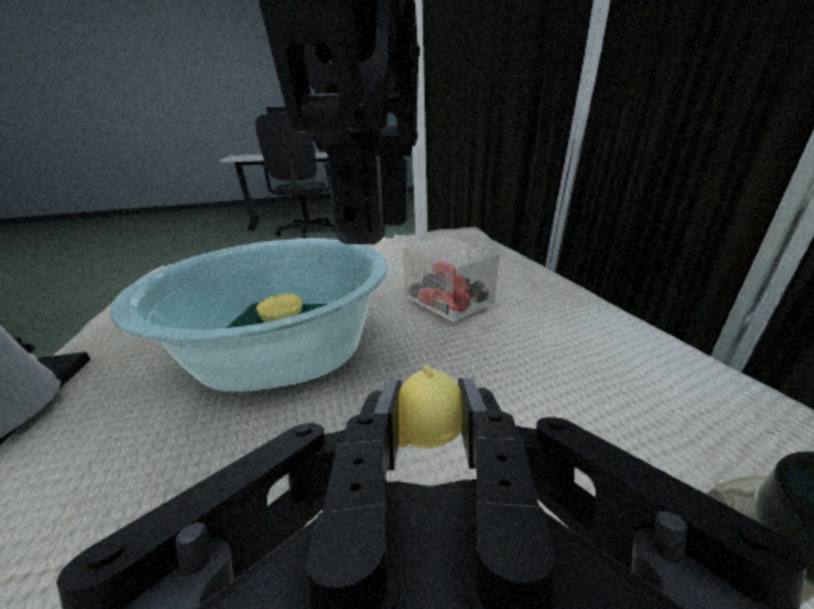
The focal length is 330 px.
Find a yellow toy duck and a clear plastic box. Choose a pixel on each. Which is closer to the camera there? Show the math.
Yellow toy duck: at (420, 402), depth ~ 13.2 cm
Clear plastic box: at (448, 277), depth ~ 40.8 cm
Compare the depths: 13.2 < 40.8
Answer: yellow toy duck
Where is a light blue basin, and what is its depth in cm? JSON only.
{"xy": [174, 302], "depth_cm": 36.4}
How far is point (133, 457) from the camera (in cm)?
26.4
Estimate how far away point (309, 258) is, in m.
0.464
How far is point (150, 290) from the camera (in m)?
0.335
